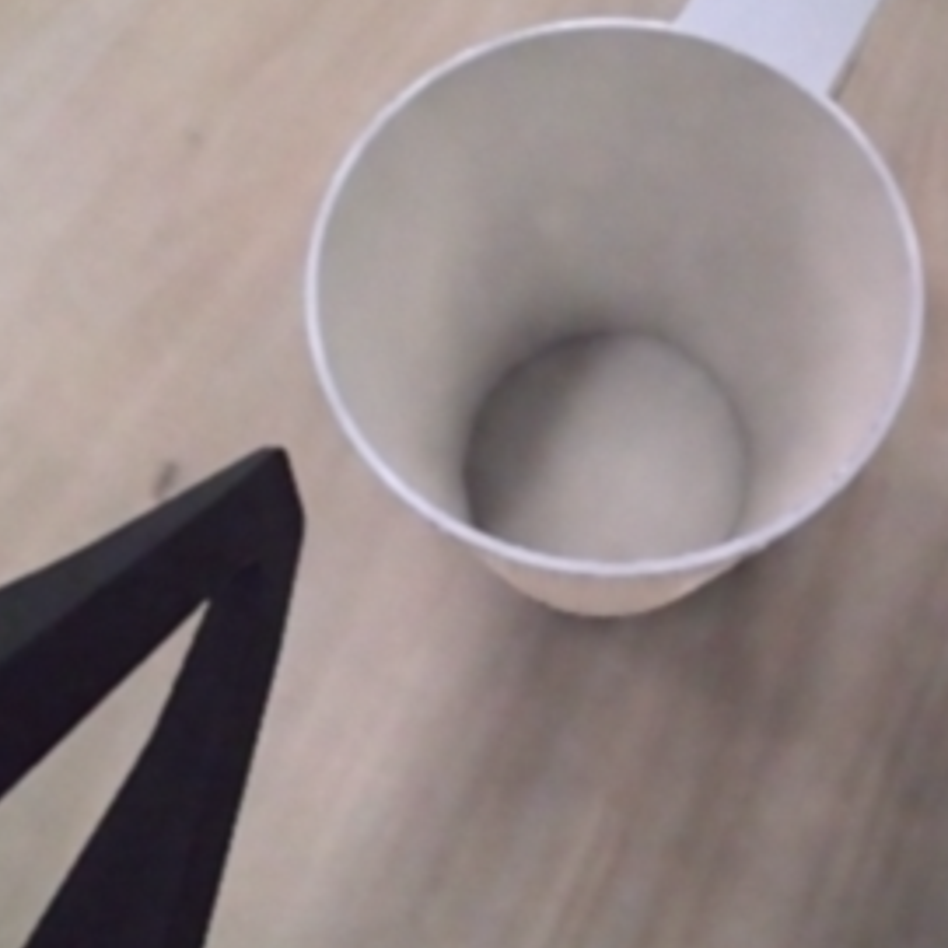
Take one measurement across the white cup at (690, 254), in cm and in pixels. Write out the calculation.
True size: about 7.2 cm
Edge pixels: (555, 24), (833, 496)
Size in pixels = sqrt((833 - 555)^2 + (496 - 24)^2) = 548 px
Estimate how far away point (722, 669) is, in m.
0.179
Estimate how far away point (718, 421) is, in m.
0.195
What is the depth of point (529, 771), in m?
0.173
